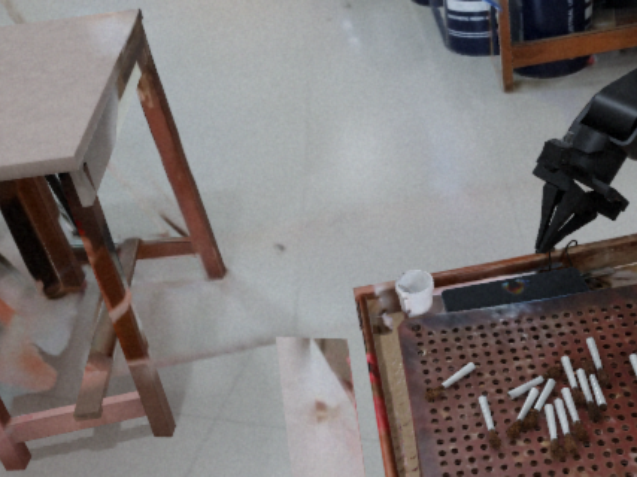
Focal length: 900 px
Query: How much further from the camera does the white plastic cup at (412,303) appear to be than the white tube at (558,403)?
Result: Around 193 millimeters.
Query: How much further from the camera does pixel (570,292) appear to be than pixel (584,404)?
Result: Around 162 millimeters.
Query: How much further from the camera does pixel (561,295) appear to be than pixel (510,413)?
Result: Around 152 millimeters.
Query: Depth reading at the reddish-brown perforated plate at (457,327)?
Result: Around 1017 millimeters.
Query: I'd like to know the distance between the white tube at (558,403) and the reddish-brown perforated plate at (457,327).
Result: Around 161 millimeters.
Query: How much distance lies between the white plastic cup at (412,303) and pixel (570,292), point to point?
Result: Around 188 millimeters.
